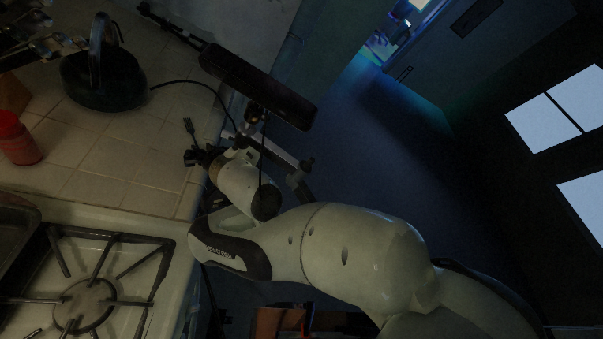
Is it the case that the burner grate near [9, 296] lies farther from the camera than the long black rack near [144, 6]? True or false?
False

Which is closer to the camera if you compare the dark green kettle near [105, 90] and the surface at [62, 5]?
The dark green kettle near [105, 90]

Distance of the red shaker near [22, 147] from the lens?
About 40.8cm

The surface at [242, 304] is it farther from camera than the surface at [271, 189]? True or false?
True

Estimate the camera's range to the surface at [230, 277].
About 135.5cm

